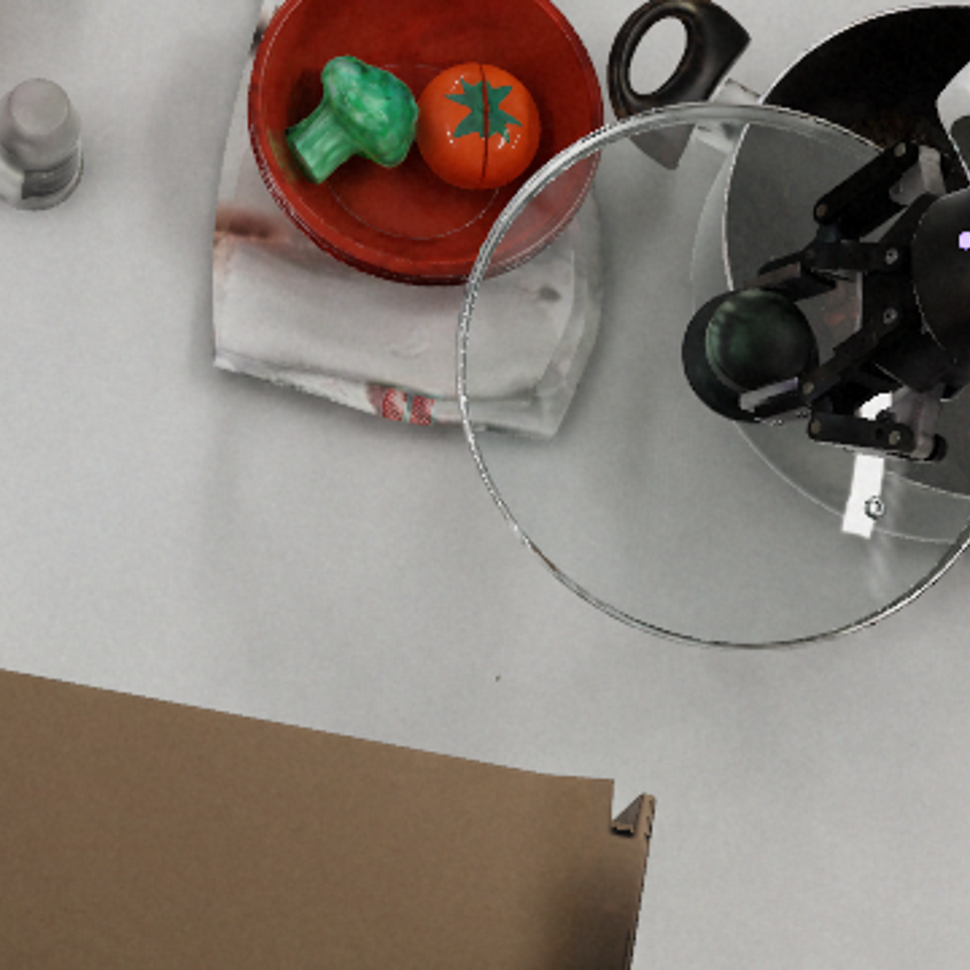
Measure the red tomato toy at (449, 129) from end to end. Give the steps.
Physical span ~ 5.2 cm
Opposite edges: (449, 70), (449, 182)
Span in the image = 182 - 70 = 112 px
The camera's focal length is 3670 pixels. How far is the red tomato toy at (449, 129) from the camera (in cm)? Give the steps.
Depth = focal length * physical span / span in the image = 3670 * 5.2 / 112 = 170.4 cm
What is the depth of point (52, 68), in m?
1.707
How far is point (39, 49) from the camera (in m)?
1.708
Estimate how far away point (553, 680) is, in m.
1.681
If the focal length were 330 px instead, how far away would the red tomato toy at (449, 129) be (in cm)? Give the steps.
Depth = focal length * physical span / span in the image = 330 * 5.2 / 112 = 15.3 cm
